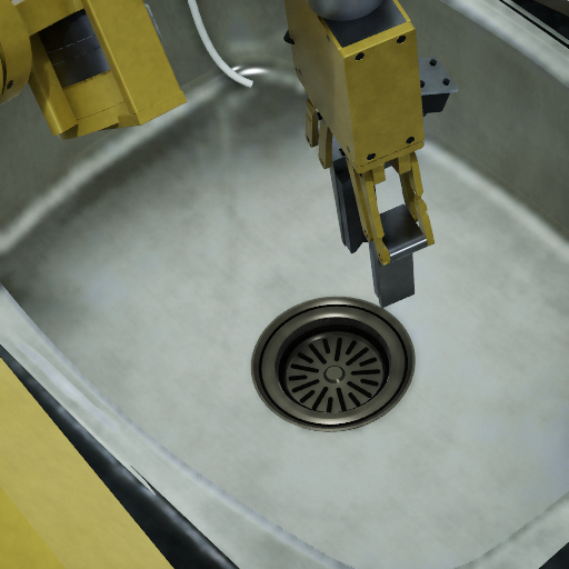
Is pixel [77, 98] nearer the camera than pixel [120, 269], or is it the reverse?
Pixel [77, 98], by the look of it.
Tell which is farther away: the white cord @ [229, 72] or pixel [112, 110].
The white cord @ [229, 72] is deeper.
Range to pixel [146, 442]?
Estimated at 1.4 metres.
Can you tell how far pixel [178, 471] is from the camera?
Roughly 1.4 metres.
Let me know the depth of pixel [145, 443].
Estimated at 1.4 metres.
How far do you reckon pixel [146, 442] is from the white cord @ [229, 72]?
They're about 0.5 metres apart.
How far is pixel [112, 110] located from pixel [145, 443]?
About 0.3 metres, straight-line.
